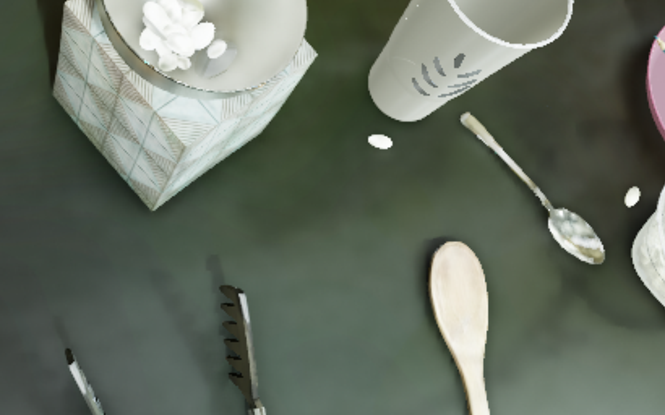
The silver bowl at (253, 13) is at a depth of fifty-three centimetres.
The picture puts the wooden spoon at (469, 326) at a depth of sixty-six centimetres.
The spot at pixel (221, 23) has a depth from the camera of fifty-three centimetres.
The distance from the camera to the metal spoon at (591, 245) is seventy-two centimetres.
